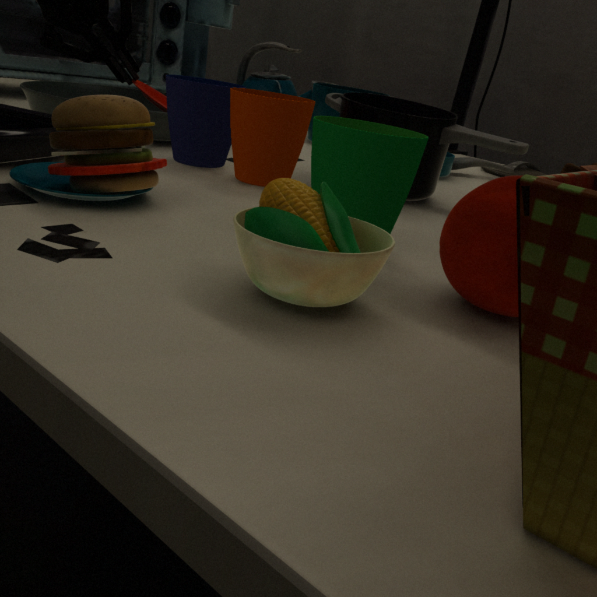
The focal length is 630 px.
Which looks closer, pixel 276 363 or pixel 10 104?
pixel 276 363

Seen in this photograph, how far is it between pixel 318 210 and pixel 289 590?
7.62 inches

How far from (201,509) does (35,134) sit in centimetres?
41.4

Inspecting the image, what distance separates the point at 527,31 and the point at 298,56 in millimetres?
680

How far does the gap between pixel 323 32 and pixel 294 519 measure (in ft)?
5.865

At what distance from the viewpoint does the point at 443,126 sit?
58.1 centimetres

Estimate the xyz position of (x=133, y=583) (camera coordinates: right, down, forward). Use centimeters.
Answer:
(-28.8, 49.9, 110.5)

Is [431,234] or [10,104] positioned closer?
[431,234]

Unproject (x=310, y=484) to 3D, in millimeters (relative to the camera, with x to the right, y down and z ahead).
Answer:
(4, 56, 188)

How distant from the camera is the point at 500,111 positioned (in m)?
1.459

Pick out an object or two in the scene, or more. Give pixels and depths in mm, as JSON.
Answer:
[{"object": "blue cup", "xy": [202, 118], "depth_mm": 591}, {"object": "toy hamburger", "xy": [92, 164], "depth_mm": 425}, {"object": "small bowl", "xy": [304, 270], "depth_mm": 288}, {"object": "orange cup", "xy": [255, 125], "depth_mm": 547}]

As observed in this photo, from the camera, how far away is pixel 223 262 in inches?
14.38

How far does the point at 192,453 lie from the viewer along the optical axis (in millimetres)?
194

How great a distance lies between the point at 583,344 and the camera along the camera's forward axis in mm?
152

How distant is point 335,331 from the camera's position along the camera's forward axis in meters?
0.297

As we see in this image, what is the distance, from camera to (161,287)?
1.035 ft

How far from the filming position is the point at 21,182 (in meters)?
0.425

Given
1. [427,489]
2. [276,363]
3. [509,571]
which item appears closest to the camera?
[509,571]
